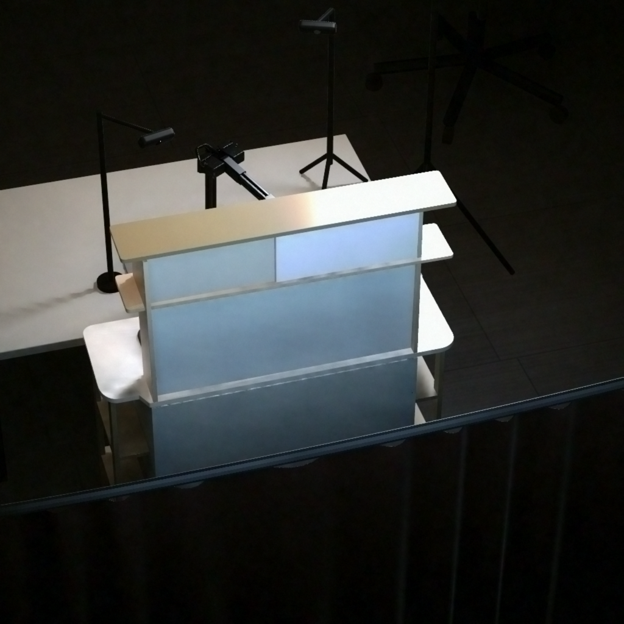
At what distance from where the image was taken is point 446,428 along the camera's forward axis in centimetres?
361.4

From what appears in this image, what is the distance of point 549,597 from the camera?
3.992 metres

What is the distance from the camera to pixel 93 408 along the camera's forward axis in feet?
17.012

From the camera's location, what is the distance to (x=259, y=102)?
6.290m

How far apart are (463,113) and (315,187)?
1178 mm

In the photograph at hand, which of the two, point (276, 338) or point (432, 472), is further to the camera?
point (276, 338)

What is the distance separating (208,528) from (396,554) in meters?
0.387

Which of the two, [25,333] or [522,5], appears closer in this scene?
[25,333]

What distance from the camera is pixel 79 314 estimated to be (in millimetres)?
4798

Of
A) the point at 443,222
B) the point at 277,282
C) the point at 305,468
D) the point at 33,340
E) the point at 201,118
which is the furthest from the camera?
the point at 201,118

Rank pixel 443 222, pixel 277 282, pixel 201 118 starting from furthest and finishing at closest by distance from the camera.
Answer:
pixel 201 118 → pixel 443 222 → pixel 277 282

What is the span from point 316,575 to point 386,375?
86.2cm

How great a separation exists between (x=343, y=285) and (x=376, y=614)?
31.52 inches

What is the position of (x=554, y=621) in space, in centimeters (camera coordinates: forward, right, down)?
(413.0, 49.6, 63.2)

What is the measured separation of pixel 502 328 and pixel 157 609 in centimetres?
195.2

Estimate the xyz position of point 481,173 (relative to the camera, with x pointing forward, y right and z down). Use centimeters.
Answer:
(599.8, 50.2, -40.9)

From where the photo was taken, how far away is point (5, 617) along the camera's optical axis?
357.6 centimetres

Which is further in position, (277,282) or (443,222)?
(443,222)

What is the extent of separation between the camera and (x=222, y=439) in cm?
449.5

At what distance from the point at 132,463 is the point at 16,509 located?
4.275ft

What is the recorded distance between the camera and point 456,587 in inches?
155.49

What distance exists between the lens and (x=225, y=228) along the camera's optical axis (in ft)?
13.761

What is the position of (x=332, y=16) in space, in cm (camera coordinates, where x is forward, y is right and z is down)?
(486.4, 4.9, -71.2)
